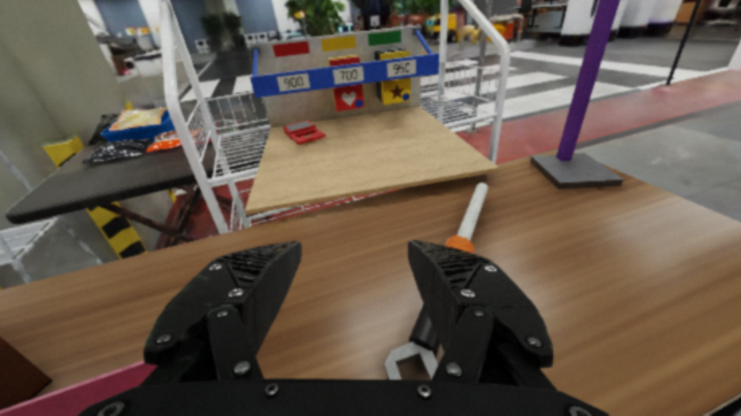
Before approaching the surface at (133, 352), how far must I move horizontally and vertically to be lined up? 0.213 meters to the left; 0.138 meters down
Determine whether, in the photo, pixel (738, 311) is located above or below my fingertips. below
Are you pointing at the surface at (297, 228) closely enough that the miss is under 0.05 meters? no
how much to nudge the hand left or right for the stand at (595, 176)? 0.361 meters to the right
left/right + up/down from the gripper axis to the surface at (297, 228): 0.086 meters to the left; 0.066 meters down
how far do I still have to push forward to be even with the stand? 0.264 meters
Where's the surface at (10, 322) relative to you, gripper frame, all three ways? 0.381 meters to the left; 0.137 meters down; 0.122 meters forward
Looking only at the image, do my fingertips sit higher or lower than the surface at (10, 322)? higher
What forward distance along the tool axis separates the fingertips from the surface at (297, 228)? 0.229 meters
